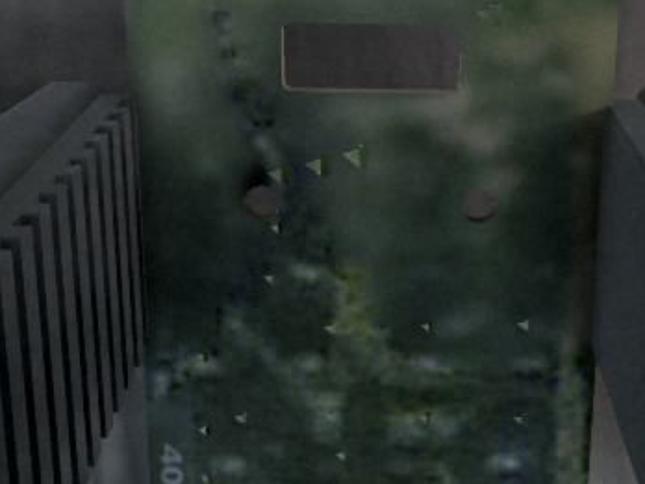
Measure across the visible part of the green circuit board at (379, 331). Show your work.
Real size ≈ 3.6 cm
Edge pixels: (148, 331), (592, 331)
Size in the image = 592 − 148 = 444 px
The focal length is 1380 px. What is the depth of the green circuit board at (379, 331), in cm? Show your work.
Distance from the camera = focal length × real size / size in the image = 1380 × 3.6 / 444 = 11.2 cm
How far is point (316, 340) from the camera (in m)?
0.112
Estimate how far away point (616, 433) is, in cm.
25.7
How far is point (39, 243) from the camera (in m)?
0.078
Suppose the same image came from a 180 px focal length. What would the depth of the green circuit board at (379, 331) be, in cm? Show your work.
Distance from the camera = focal length × real size / size in the image = 180 × 3.6 / 444 = 1.5 cm
